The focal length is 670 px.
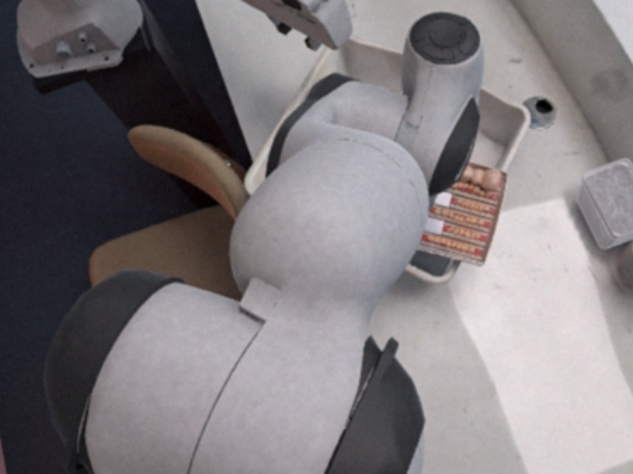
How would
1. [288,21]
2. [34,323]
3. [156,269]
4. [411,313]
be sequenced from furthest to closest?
[34,323]
[156,269]
[411,313]
[288,21]

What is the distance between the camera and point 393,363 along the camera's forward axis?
1.215ft

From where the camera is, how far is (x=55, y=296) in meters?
1.914

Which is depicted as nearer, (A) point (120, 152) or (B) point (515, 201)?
(B) point (515, 201)

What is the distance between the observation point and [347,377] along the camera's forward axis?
1.156 feet

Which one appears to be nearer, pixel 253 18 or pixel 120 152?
pixel 253 18

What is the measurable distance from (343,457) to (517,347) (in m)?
0.693

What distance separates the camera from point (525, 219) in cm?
102.1

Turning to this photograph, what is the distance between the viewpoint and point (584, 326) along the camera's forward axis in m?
0.958

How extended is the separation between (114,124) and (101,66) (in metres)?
0.896

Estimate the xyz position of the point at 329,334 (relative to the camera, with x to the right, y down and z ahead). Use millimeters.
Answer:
(7, 53, 370)

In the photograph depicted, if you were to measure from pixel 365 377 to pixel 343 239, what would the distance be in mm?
75

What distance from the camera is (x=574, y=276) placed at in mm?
983

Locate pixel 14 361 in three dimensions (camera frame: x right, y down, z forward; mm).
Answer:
(-803, 332, 1872)

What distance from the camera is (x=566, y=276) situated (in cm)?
98.5

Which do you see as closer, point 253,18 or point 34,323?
point 253,18

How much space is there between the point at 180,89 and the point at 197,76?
75.0 centimetres

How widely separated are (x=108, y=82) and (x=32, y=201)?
884 mm

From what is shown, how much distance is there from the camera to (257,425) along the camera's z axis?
33.7 centimetres

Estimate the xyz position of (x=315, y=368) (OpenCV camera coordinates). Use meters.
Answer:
(0.000, 0.068, 0.353)

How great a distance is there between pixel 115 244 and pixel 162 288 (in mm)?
1125

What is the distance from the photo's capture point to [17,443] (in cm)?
180.2

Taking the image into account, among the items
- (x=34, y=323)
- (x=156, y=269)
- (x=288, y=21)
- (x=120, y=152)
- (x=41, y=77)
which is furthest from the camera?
(x=120, y=152)
